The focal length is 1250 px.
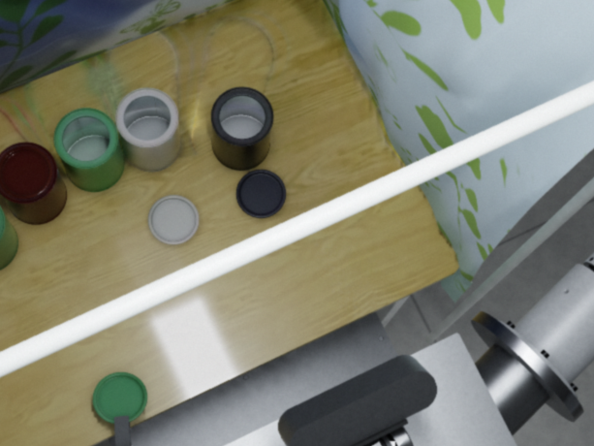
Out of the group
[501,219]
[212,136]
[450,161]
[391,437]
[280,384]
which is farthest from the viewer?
[280,384]

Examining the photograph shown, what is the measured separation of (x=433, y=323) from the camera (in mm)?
2874

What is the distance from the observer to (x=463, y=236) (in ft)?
6.419

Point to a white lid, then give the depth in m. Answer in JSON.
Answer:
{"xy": [170, 222], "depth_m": 2.130}

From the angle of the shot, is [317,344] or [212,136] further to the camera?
[317,344]

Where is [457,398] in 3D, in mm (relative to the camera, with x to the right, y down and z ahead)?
(176, 192, 1367)

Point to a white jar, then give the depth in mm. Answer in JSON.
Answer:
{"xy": [146, 124], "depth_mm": 2170}

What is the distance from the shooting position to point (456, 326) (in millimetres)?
2876

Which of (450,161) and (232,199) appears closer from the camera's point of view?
(450,161)

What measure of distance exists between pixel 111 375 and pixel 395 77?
2.248 feet

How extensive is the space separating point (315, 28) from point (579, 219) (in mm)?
1019

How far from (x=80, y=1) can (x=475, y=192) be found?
67.2 cm

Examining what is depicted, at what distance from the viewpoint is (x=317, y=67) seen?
221.9cm

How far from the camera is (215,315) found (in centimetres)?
209.9

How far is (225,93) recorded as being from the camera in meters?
2.050

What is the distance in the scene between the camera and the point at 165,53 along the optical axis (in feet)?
7.242

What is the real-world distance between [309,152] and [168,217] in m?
0.272

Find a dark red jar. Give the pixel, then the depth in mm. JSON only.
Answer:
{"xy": [52, 199], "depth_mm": 2036}

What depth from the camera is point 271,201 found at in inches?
84.68

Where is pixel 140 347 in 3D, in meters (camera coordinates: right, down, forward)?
(-0.260, 0.207, 2.078)

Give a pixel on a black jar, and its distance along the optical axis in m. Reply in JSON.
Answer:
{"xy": [234, 120], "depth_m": 2.182}

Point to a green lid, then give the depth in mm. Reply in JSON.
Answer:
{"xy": [111, 390], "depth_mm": 2015}
